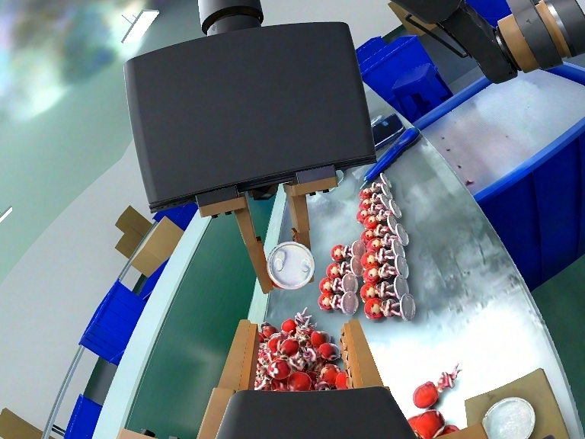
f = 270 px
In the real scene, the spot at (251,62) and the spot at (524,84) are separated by 89 cm, point to point.
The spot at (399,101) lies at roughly 148 cm from the camera.
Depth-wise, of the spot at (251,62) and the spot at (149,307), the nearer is the spot at (251,62).
